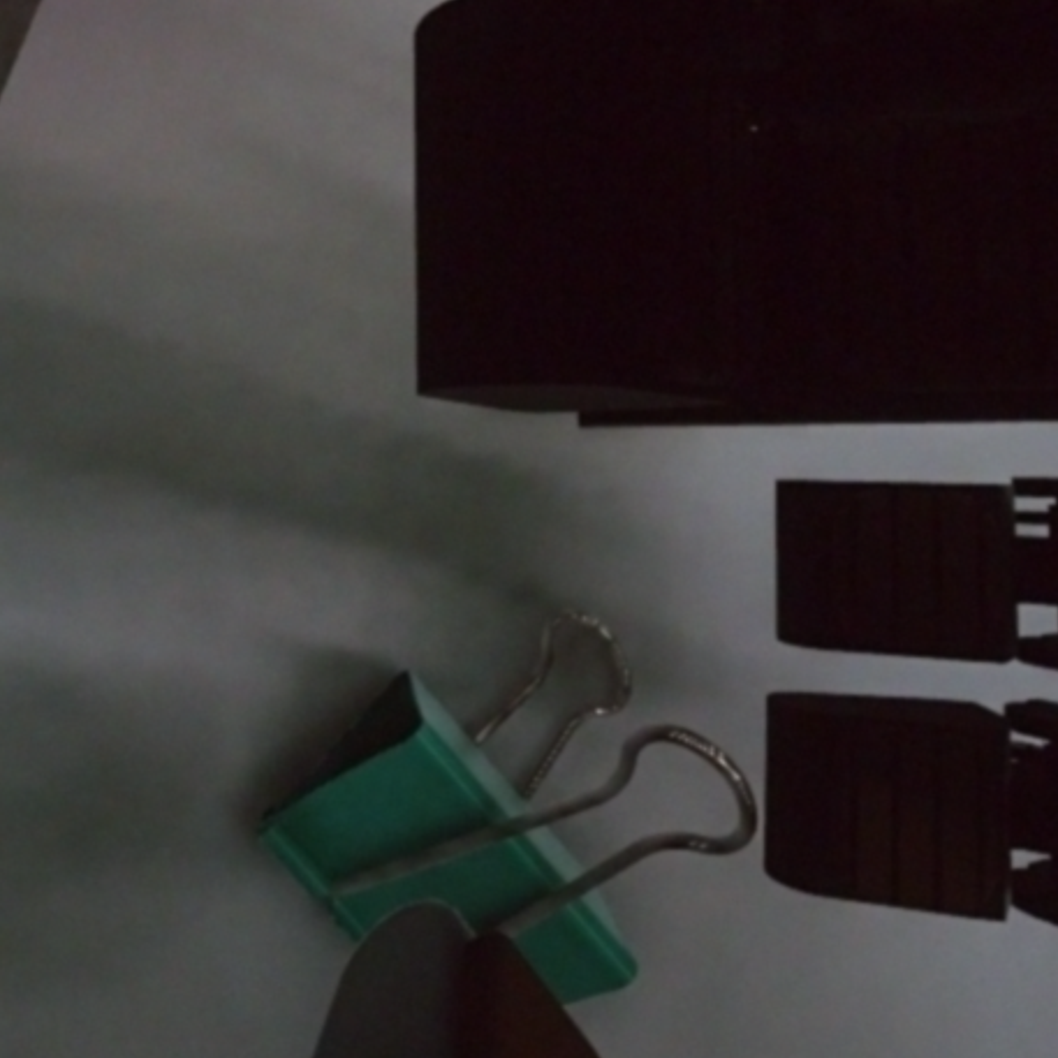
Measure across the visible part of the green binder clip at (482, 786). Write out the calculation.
True size ≈ 4.1 cm
Endpoints: (384, 688), (610, 915)
Size in pixels = √((610 − 384)² + (915 − 688)²) = 320 px
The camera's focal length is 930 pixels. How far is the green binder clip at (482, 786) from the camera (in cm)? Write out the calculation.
Depth = focal length × true size ÷ size in pixels = 930 × 4.1 ÷ 320 = 11.9 cm
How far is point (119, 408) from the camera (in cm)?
12.0
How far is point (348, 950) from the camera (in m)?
0.121
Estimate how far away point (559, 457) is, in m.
0.146
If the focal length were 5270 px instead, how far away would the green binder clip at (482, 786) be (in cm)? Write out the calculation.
Depth = focal length × true size ÷ size in pixels = 5270 × 4.1 ÷ 320 = 67.5 cm
